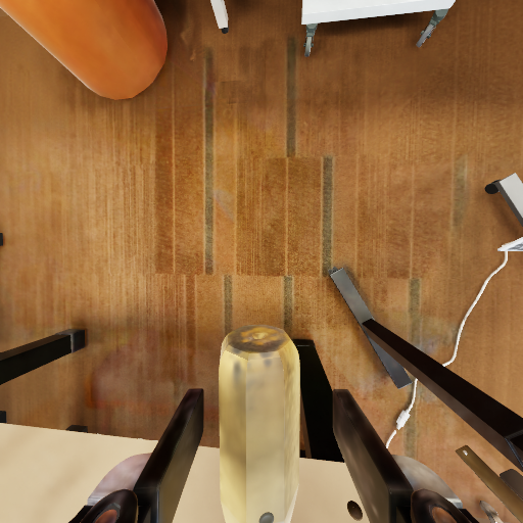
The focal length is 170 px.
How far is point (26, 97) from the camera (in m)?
1.012
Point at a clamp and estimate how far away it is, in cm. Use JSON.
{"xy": [509, 487], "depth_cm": 20.3}
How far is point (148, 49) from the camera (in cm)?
82.1
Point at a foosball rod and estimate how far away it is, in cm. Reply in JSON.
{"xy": [245, 393], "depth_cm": 6.1}
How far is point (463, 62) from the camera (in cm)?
78.0
